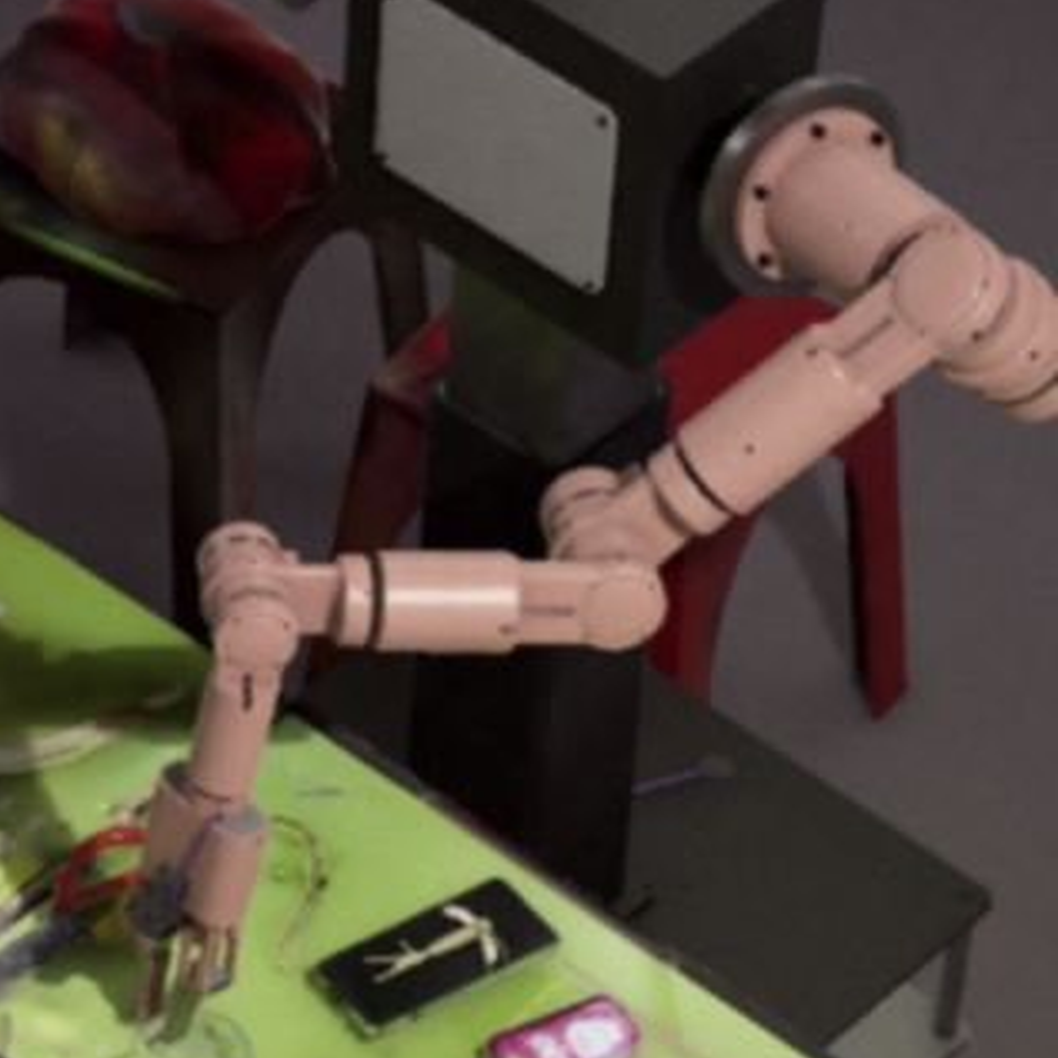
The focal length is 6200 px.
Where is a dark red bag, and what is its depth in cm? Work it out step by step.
Location: (131, 141)
Edge pixels: (46, 10), (279, 216)
Size in the image = sqrt((279 - 46)^2 + (216 - 10)^2) = 311 px
True size: about 28.2 cm
Depth = focal length * true size / size in the image = 6200 * 28.2 / 311 = 562.2 cm
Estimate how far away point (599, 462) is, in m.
4.645
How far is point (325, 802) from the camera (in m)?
4.481
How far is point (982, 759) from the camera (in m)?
5.656
